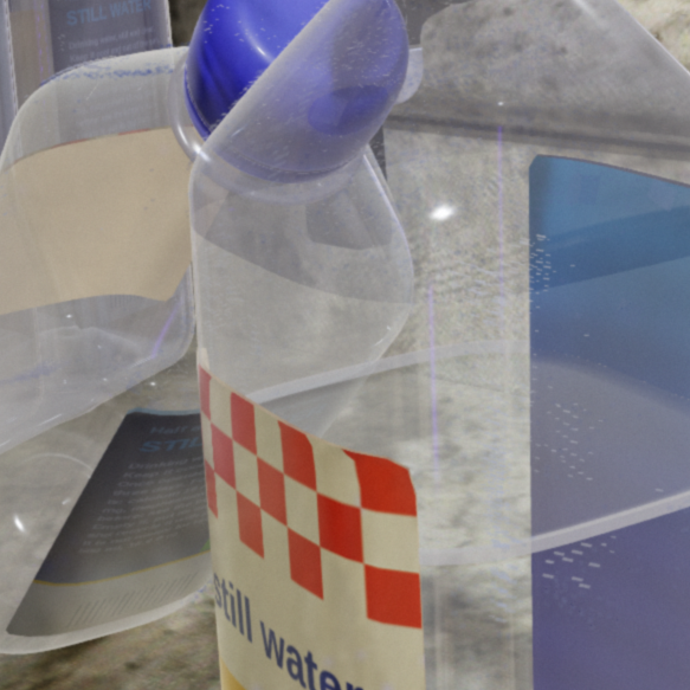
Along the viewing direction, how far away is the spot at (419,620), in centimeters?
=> Approx. 20.6 cm.
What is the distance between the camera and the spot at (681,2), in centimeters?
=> Approx. 44.8 cm.
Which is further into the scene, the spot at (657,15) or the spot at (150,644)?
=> The spot at (657,15).
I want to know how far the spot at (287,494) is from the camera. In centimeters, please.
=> Approx. 21.6 cm.
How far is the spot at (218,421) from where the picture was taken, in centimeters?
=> Approx. 23.0 cm.
